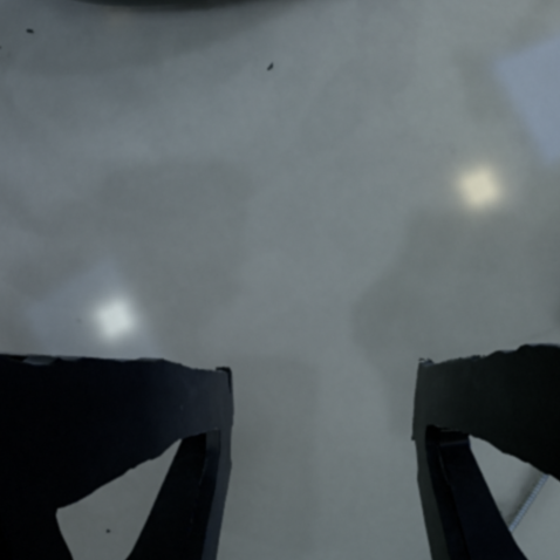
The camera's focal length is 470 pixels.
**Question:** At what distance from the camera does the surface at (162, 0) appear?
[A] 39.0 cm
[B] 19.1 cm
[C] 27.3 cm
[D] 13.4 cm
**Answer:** D

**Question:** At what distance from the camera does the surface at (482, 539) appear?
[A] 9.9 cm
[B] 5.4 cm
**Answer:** B

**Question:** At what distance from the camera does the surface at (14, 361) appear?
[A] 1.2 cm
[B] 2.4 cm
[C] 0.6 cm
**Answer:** B

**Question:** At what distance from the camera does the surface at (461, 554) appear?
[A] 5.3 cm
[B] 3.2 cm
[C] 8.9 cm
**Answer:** A

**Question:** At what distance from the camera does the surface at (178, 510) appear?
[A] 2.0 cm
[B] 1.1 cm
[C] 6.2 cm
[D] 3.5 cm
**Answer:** C

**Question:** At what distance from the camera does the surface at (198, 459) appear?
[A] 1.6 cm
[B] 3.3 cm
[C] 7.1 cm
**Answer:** C

